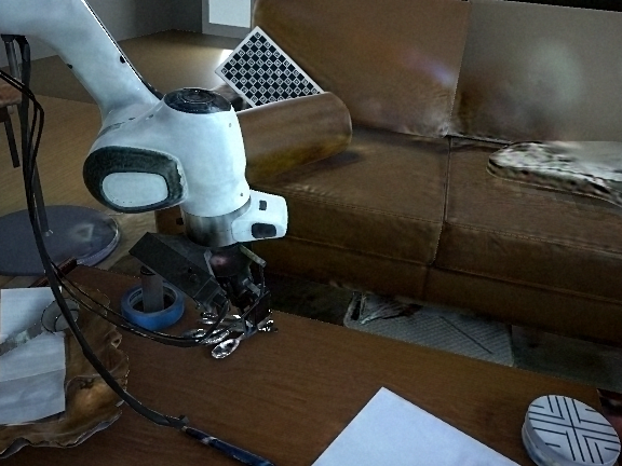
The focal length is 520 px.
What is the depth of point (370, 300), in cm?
155.0
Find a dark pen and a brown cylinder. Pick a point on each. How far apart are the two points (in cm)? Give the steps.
Dark pen: at (221, 446), depth: about 60.7 cm
Brown cylinder: at (283, 140), depth: about 125.8 cm
Gap across the image: about 47.5 cm
Depth gap = 125.8 - 60.7 = 65.1 cm
Distance = sqrt(gap across the image^2 + depth gap^2) = sqrt(47.5^2 + 65.1^2) = 80.6 cm
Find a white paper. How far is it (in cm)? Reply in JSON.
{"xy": [13, 400], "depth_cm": 61.6}
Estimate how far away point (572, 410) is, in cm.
66.0
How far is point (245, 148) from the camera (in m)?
1.197
